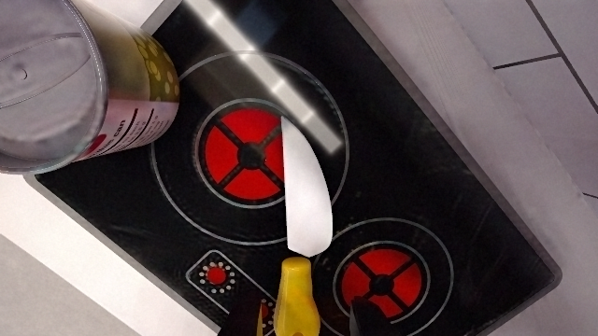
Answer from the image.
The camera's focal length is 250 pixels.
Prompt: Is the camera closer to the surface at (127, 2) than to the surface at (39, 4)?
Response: no

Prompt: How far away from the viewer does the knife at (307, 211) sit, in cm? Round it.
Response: 14 centimetres

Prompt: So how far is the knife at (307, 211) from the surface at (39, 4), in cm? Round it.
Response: 13 centimetres

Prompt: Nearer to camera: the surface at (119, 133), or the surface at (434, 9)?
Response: the surface at (119, 133)

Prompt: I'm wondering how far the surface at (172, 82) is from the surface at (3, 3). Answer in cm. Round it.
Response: 5 centimetres

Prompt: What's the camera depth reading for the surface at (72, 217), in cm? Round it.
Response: 14 centimetres

